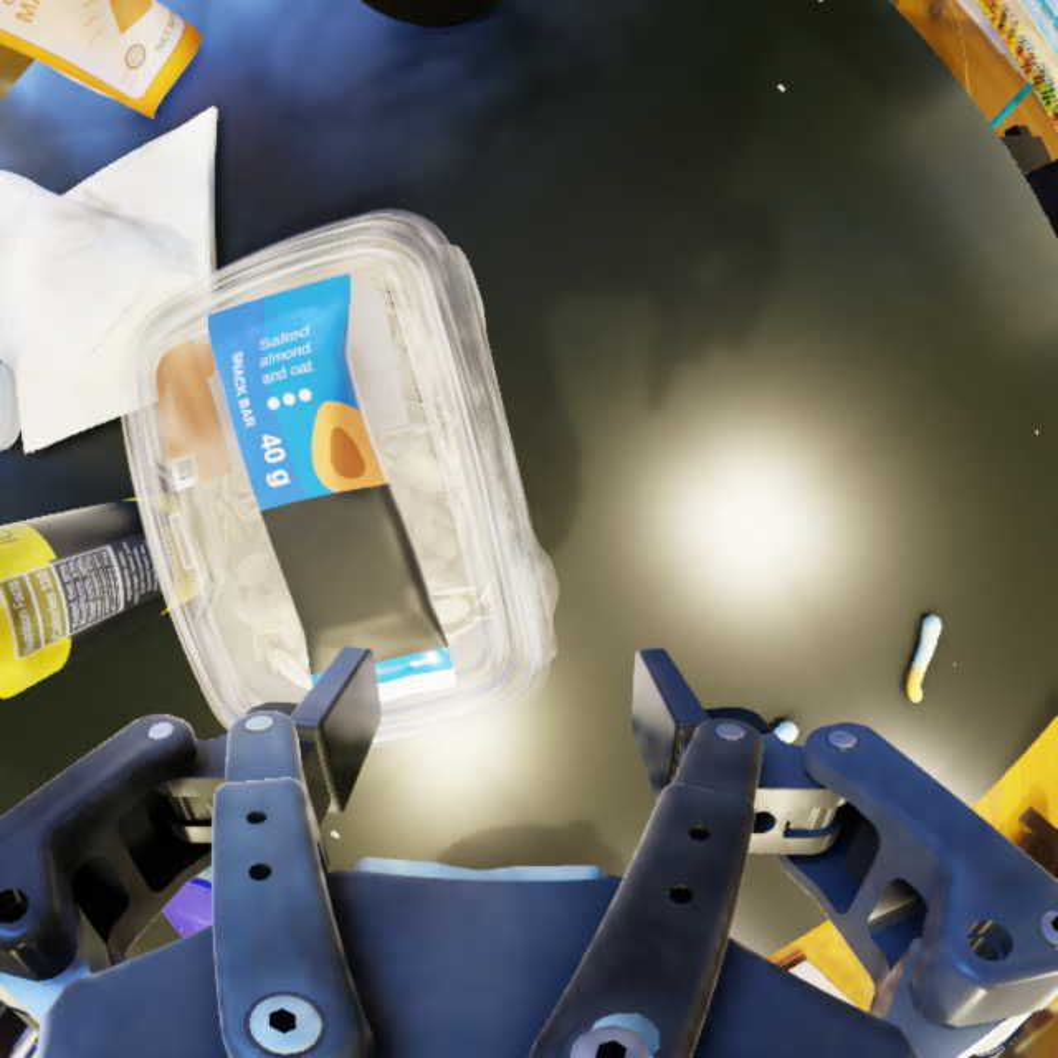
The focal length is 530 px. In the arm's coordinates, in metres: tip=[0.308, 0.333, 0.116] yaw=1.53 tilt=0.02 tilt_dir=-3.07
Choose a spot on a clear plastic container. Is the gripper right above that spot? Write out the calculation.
Clear plastic container: at (531, 690)
Where the gripper would land: (511, 609)
Offset right in the picture ≈ 0.006 m
Offset up in the picture ≈ -0.026 m
Picture right, in the arm's axes = (cos(yaw), sin(yaw)) = (cos(1.53), sin(1.53)) = (0.041, 0.999)
Picture up, in the arm's axes = (-sin(yaw), cos(yaw)) = (-0.999, 0.041)
Move = offset right × picture right + offset up × picture up = 0.006 × (0.041, 0.999) + (-0.026) × (-0.999, 0.041) = (0.026, 0.005) m
Goal = tip + move = (0.308, 0.333) + (0.026, 0.005) = (0.334, 0.338) m
Length of the move = √(0.026² + 0.005²) = 0.026 m
Lined up (within 0.02 m)? 0.026 ≥ 0.02, so no
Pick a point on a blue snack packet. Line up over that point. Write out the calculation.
Blue snack packet: at (334, 569)
Where the gripper would land: (511, 609)
Offset right in the picture ≈ -0.053 m
Offset up in the picture ≈ 0.021 m
Picture right, in the arm's axes = (cos(yaw), sin(yaw)) = (cos(1.53), sin(1.53)) = (0.041, 0.999)
Picture up, in the arm's axes = (-sin(yaw), cos(yaw)) = (-0.999, 0.041)
Move = offset right × picture right + offset up × picture up = -0.053 × (0.041, 0.999) + 0.021 × (-0.999, 0.041) = (-0.023, -0.052) m
Goal = tip + move = (0.308, 0.333) + (-0.023, -0.052) = (0.285, 0.281) m
Length of the move = √((-0.023)² + (-0.052)²) = 0.057 m
Already lined up (within 0.02 m)? 0.057 ≥ 0.02, so no
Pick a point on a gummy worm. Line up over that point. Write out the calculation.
Gummy worm: at (926, 638)
Where the gripper would land: (511, 609)
Offset right in the picture ≈ 0.230 m
Offset up in the picture ≈ -0.043 m
Picture right, in the arm's axes = (cos(yaw), sin(yaw)) = (cos(1.53), sin(1.53)) = (0.041, 0.999)
Picture up, in the arm's axes = (-sin(yaw), cos(yaw)) = (-0.999, 0.041)
Move = offset right × picture right + offset up × picture up = 0.230 × (0.041, 0.999) + (-0.043) × (-0.999, 0.041) = (0.052, 0.228) m
Goal = tip + move = (0.308, 0.333) + (0.052, 0.228) = (0.360, 0.561) m
Length of the move = √(0.052² + 0.228²) = 0.234 m
Already lined up (within 0.02 m)? 0.234 ≥ 0.02, so no
